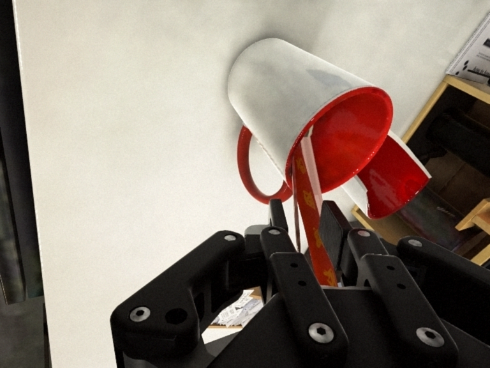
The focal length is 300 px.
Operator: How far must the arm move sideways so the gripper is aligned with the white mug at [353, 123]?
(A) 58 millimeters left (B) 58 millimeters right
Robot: (B)
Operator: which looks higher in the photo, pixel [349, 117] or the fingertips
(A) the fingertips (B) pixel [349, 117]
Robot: (B)
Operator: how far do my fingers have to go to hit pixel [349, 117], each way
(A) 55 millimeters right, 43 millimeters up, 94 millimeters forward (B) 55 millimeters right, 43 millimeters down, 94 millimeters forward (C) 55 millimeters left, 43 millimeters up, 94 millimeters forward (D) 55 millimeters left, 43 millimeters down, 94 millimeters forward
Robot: (A)
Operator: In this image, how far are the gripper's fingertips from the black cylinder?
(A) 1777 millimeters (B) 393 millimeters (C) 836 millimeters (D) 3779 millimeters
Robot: (B)
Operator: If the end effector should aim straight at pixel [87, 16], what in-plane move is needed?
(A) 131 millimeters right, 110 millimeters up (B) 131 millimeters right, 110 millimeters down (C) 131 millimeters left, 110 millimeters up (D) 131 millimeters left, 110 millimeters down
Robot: (C)
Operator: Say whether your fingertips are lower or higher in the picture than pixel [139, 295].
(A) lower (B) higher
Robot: (B)
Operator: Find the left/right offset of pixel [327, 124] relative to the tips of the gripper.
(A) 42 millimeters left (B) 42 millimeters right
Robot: (B)
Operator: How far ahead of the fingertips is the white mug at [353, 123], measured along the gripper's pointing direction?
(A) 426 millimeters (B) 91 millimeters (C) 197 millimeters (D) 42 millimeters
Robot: (B)
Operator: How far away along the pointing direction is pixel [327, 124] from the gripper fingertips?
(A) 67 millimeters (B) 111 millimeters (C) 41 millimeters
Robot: (B)
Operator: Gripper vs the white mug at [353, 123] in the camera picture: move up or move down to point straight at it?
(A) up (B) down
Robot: (A)
